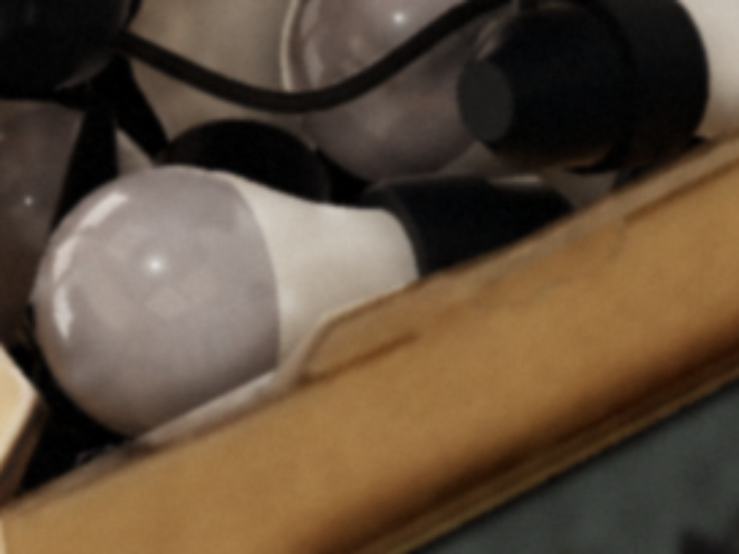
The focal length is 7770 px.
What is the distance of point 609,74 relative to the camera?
1.666m

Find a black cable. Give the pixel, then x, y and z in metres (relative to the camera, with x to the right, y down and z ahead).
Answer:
(196,71), at (-0.037, -0.044, 1.668)

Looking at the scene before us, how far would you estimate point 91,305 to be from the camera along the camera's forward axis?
1640 millimetres

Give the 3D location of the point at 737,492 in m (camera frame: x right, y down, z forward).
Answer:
(0.081, 0.048, 1.715)

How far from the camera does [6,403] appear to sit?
1618mm

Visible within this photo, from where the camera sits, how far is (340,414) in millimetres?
1657

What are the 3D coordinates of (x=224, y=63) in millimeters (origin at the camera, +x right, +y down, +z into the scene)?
(-33, -48, 1742)

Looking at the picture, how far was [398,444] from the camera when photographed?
5.497 feet

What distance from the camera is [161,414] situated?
1.646 metres

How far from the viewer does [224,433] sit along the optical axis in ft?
5.376

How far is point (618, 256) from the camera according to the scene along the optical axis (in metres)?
1.674
